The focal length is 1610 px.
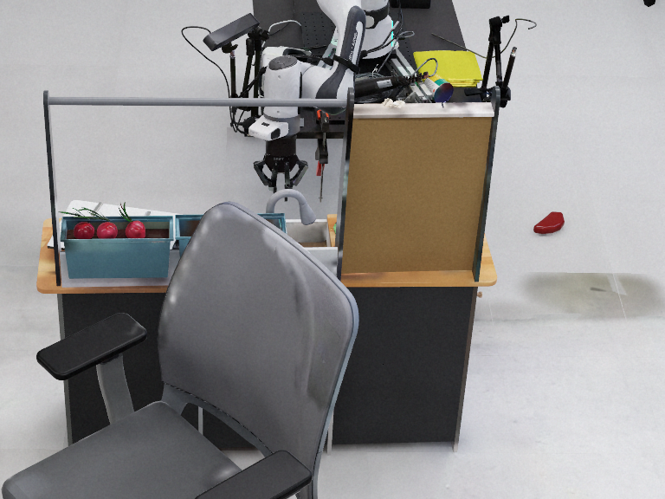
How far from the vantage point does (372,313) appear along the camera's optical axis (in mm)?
3978

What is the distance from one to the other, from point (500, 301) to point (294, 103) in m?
1.406

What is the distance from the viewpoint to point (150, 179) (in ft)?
17.254

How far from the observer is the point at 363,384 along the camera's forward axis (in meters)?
4.114

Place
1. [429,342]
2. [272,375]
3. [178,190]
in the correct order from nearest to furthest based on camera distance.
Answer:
[272,375] < [429,342] < [178,190]

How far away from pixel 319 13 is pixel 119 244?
1279 mm

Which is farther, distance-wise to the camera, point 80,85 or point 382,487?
point 80,85

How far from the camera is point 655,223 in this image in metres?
5.179

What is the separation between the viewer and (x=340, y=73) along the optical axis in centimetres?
380.4

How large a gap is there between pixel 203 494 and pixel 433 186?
103.1 cm

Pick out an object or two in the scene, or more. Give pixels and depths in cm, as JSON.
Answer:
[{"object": "grey faucet", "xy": [306, 220], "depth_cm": 388.1}, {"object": "radish", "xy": [132, 230], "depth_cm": 376.7}]

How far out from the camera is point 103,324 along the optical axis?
3559mm

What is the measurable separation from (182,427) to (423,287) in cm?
73.1

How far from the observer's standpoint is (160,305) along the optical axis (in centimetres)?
390.8

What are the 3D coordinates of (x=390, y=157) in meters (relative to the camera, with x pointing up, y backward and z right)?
(0.215, -3.748, 0.136)

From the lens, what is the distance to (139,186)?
522.4 centimetres

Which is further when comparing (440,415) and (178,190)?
(178,190)

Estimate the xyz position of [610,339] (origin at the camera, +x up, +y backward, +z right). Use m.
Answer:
(-0.261, -4.697, 0.811)
